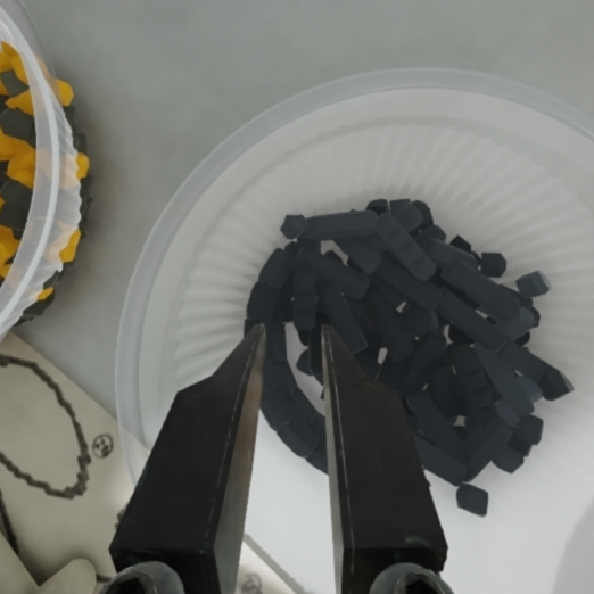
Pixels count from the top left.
- Which is nearer to us in this shot, the spot at (439, 396) or the spot at (355, 585)? Reply in plain English.
- The closer one is the spot at (355, 585).
- Roughly how far is the cream mallet located at (17, 592) from the spot at (439, 396) in the actual scene? Reply in plain English.
- Straight line: 16.0 centimeters.
- From this vantage point, how far off is the cream mallet located at (17, 592)? Reply in plain English.
- About 14.2 centimeters.
- For this image, determine the depth of the spot at (84, 205). Reply in plain English.
- It's 12.7 centimeters away.
